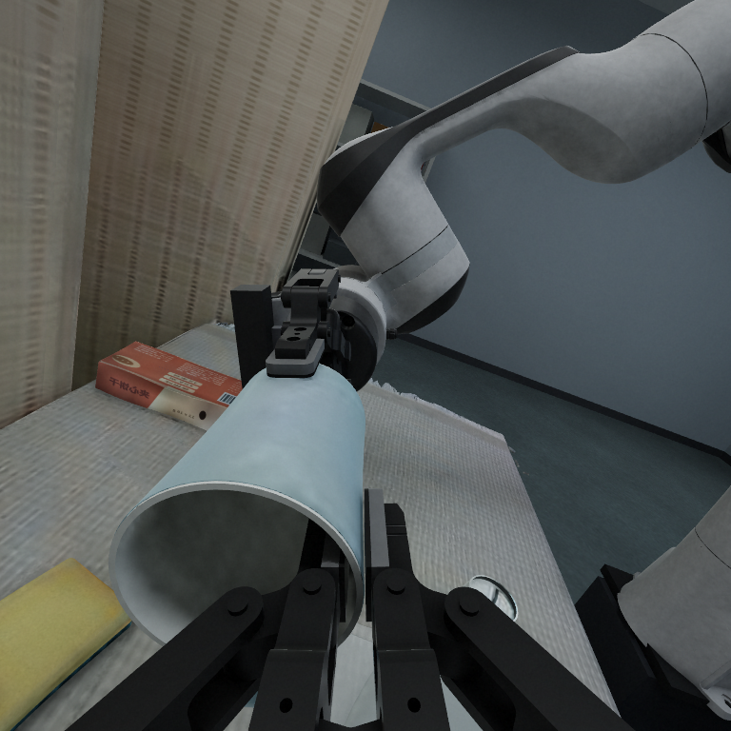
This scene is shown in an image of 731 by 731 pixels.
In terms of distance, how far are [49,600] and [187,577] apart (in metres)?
0.24

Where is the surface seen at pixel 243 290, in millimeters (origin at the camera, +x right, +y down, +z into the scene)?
(-95, -58, 314)

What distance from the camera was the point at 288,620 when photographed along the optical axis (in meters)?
0.10

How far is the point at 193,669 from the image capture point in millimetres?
88

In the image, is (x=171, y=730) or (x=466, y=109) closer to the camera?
(x=171, y=730)

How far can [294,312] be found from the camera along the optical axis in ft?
0.70

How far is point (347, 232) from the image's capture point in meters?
0.38

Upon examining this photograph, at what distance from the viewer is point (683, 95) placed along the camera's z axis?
32.3 cm

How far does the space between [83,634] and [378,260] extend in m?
0.37

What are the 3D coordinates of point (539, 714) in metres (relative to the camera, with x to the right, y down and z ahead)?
(0.035, 0.069, 0.081)

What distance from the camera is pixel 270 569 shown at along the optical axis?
16.7 cm

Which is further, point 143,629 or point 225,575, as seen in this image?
point 225,575

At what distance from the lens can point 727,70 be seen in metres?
0.32

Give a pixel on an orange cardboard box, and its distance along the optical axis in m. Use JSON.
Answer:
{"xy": [176, 377], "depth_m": 0.577}

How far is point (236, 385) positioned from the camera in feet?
2.01

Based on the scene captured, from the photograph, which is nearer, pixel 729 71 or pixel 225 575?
pixel 225 575

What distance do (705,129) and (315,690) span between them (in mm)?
480

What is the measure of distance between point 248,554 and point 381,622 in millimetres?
92
